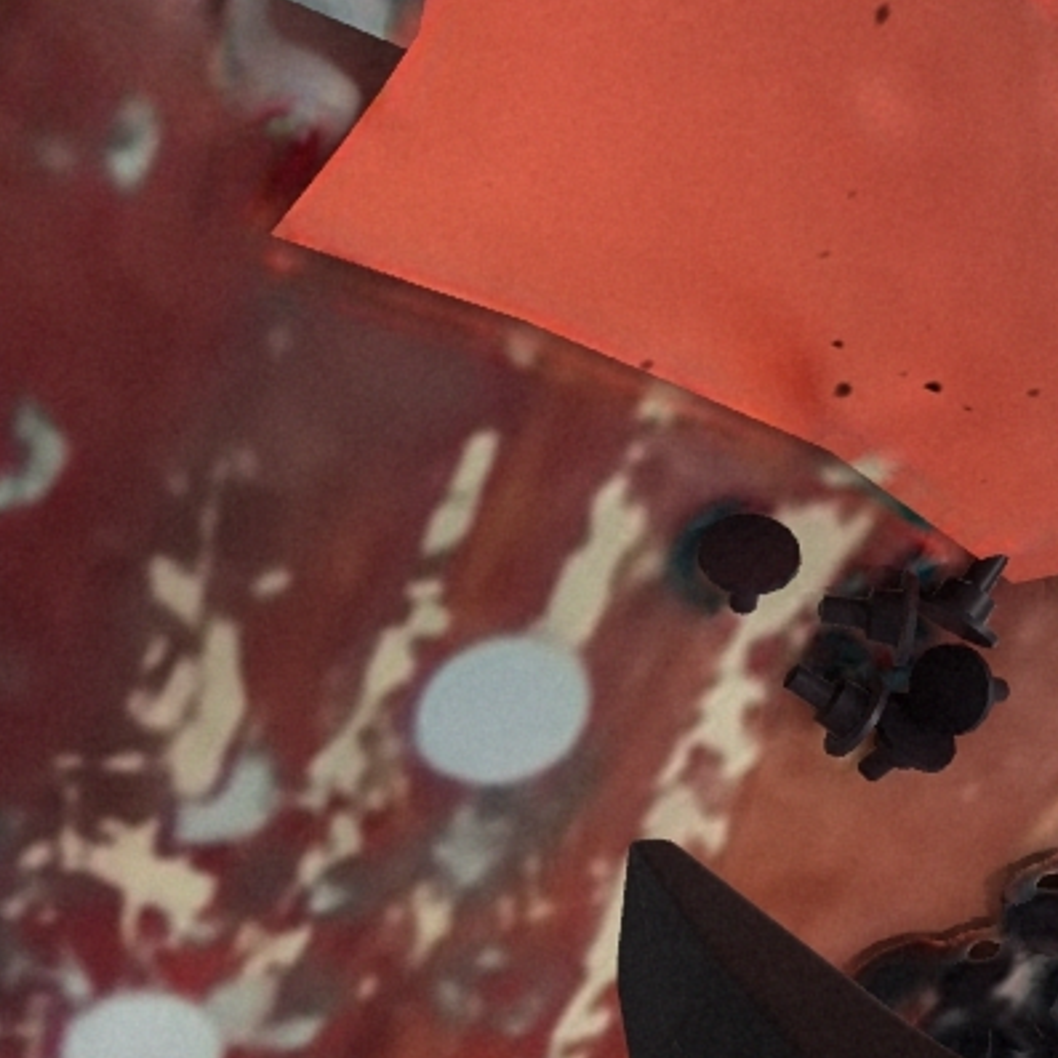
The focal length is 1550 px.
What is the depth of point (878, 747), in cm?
24.1
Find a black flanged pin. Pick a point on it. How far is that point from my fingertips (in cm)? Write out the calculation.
Where the fingertips would meet: pixel (304, 917), depth ≈ 11.5 cm
Black flanged pin: pixel (899, 611), depth ≈ 22.4 cm
Forward = object depth - fingertip depth = 22.4 - 11.5 = 10.9 cm
Right of the fingertips ≈ 8.4 cm
Down from the fingertips ≈ -2.1 cm
Total distance = sqrt(forward^2 + right^2 + down^2) = sqrt(10.9^2 + 8.4^2 + (-2.1)^2) = 13.9 cm
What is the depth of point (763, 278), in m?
0.188
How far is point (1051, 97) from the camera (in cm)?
17.8
